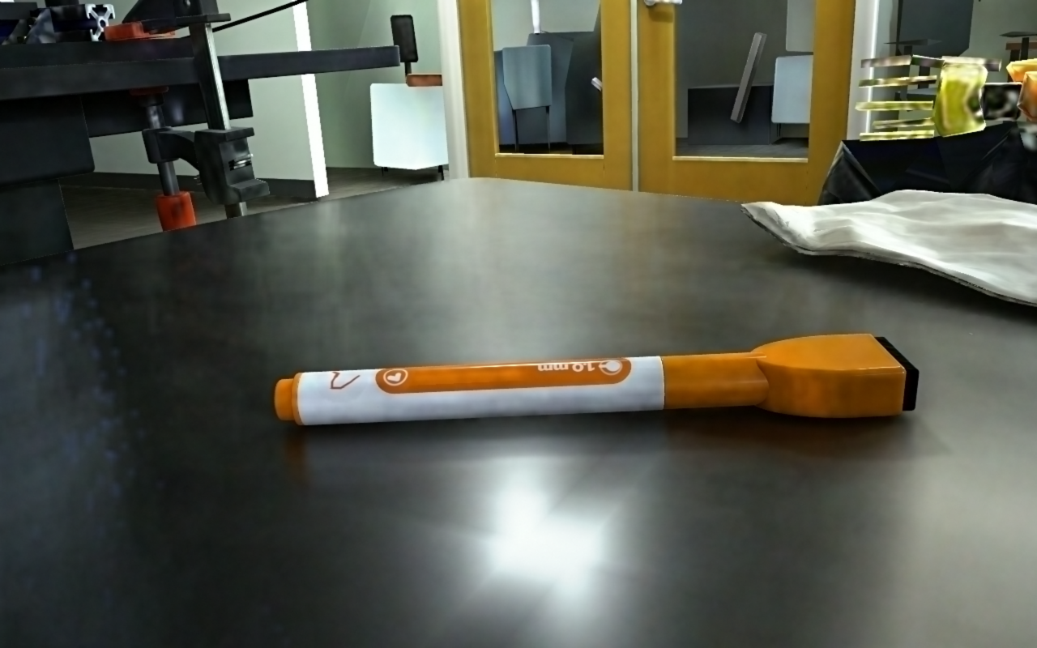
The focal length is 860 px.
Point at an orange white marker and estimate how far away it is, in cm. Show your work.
Position in the image: (496, 385)
Edges: (274, 399), (664, 382)
Size in pixels = √((664 − 274)² + (399 − 382)²) = 390 px
Actual size ≈ 7.5 cm
Distance = focal length × actual size ÷ size in pixels = 860 × 7.5 ÷ 390 = 16.5 cm
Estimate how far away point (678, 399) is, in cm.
16.2
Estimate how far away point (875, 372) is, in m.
0.155
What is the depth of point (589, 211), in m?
0.366
